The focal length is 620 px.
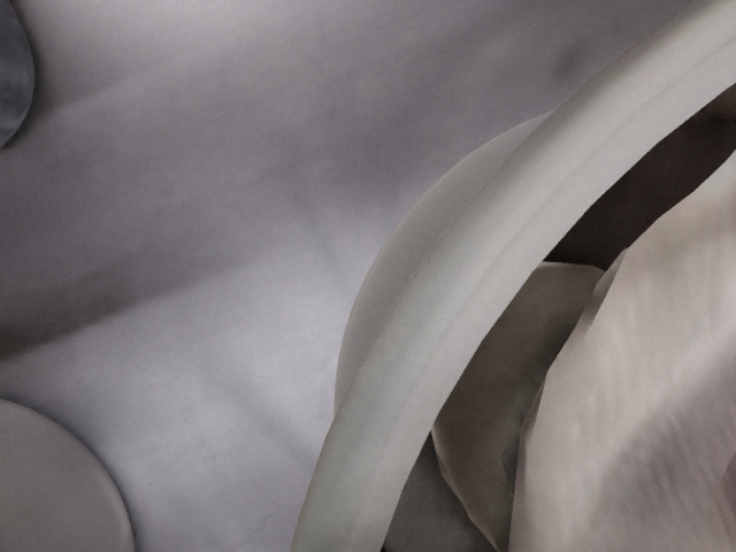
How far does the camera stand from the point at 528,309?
0.561 feet

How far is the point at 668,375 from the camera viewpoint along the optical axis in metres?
0.128

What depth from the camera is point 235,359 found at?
1.282ft

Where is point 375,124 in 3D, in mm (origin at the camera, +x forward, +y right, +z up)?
(369, 4, 90)

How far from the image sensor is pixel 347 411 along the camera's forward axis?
78mm

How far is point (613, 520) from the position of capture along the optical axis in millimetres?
122

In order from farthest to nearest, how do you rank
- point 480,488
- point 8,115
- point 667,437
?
1. point 8,115
2. point 480,488
3. point 667,437

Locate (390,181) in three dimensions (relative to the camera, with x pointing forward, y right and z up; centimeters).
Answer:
(37.3, 1.4, 5.7)

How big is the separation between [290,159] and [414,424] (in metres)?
0.313

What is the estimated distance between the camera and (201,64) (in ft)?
1.202

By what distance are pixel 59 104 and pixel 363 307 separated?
297 mm

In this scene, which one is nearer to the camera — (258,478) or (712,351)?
(712,351)

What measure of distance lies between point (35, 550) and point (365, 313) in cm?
25.8

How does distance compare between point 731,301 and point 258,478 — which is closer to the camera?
point 731,301

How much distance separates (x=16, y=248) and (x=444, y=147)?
270mm

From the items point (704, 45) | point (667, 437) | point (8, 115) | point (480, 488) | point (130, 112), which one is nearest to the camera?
point (704, 45)

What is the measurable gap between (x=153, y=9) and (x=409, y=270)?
311mm

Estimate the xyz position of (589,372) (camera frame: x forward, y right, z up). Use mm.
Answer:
(127, 45, -20)

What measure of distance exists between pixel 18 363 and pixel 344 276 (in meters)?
0.215

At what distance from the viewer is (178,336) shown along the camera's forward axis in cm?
39.0

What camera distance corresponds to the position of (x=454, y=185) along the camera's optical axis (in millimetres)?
155

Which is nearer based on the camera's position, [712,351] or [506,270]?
[506,270]

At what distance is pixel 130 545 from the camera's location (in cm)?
39.7
